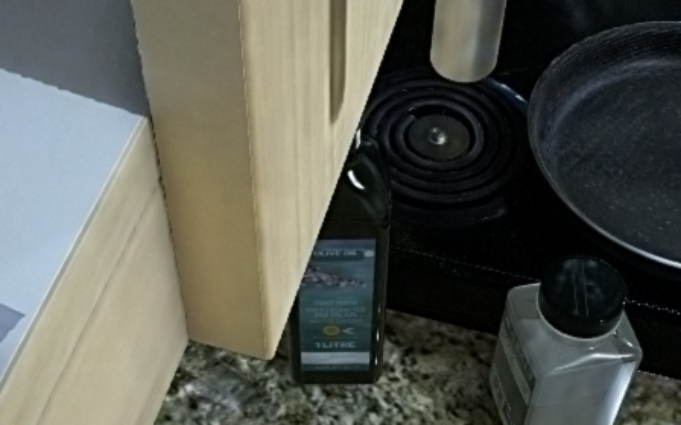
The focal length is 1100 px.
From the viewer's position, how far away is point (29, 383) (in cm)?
15.1

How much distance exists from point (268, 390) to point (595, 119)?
36.9cm

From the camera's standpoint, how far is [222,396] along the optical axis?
0.879m

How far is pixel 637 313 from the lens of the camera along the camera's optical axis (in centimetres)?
86.6

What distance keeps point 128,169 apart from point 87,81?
1.9 cm

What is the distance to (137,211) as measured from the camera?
0.586 feet

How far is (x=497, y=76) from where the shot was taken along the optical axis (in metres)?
1.034

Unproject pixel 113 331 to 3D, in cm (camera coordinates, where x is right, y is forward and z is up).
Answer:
(-3.7, 18.0, -2.0)

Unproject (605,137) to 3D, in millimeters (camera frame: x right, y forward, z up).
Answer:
(225, 968, 65)

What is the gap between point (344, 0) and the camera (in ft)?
0.703

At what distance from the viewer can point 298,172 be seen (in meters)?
0.207

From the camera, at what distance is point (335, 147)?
240 millimetres

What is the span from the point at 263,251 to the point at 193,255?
0.015 meters
